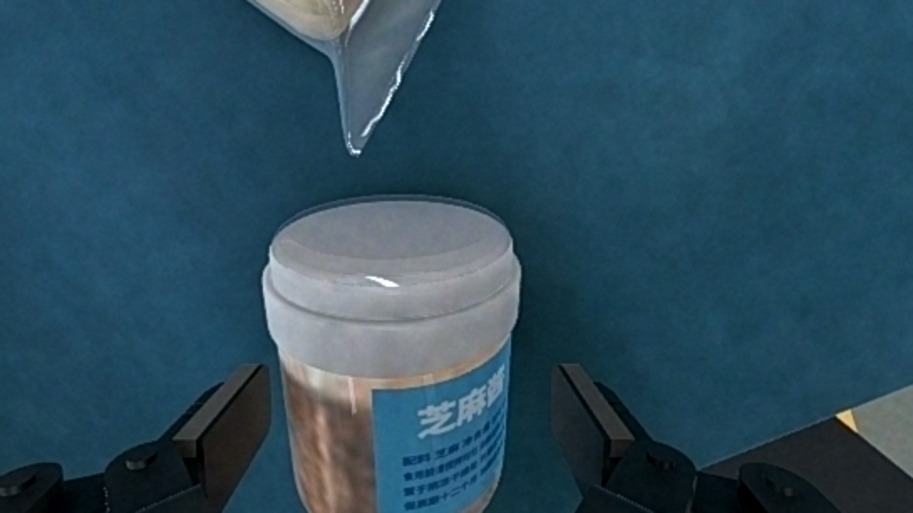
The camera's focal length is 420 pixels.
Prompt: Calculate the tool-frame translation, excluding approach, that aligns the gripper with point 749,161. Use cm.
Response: It's 12.3 cm right and 7.0 cm up in the gripper's frame.

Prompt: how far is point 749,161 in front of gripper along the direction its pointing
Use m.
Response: It's 0.030 m.

